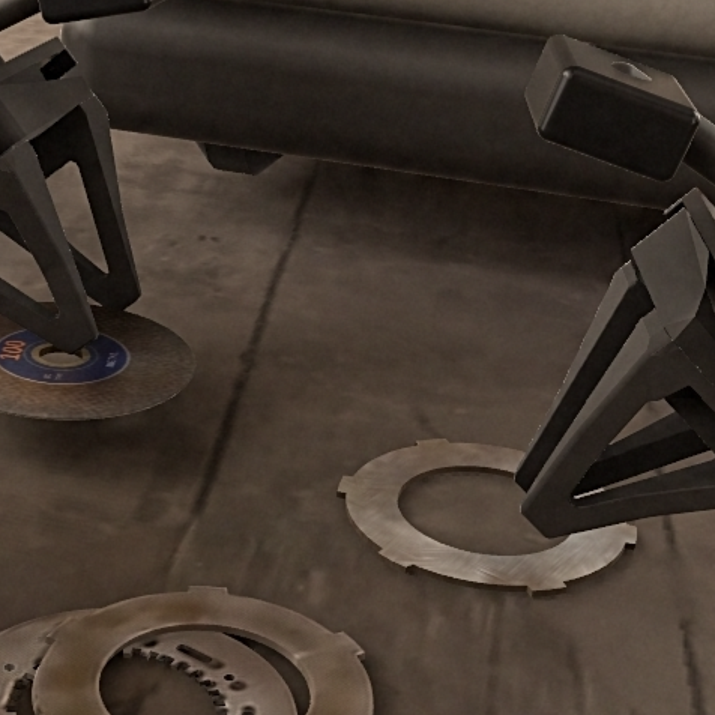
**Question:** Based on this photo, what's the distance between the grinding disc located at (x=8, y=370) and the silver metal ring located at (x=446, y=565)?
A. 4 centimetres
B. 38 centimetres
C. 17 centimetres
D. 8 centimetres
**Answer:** C

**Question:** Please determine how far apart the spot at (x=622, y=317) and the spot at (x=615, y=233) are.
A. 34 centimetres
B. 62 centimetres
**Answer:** A

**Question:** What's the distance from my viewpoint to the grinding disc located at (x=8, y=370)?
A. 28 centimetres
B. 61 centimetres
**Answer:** B

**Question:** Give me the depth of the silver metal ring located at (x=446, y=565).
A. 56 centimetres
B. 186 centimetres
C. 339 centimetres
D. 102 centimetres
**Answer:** A

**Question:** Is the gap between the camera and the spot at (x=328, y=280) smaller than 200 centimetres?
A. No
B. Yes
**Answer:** B

